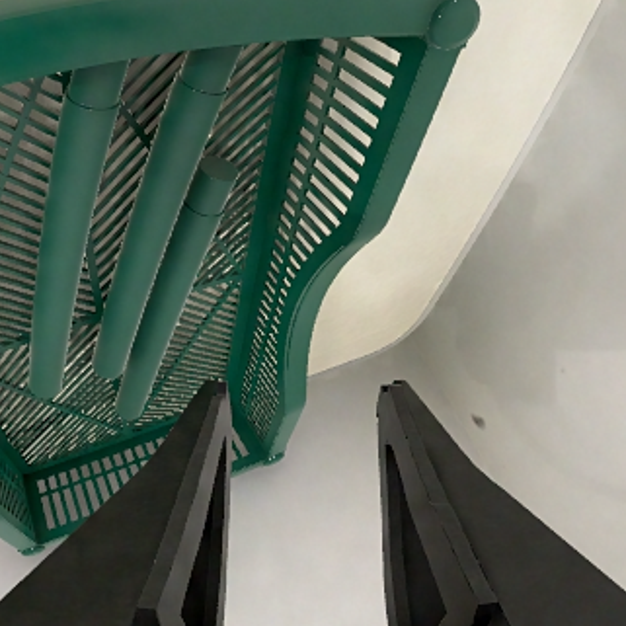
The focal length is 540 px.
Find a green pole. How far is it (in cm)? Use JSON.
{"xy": [203, 90], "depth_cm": 17.9}
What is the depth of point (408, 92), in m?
0.173
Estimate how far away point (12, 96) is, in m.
0.163
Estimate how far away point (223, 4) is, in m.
0.115
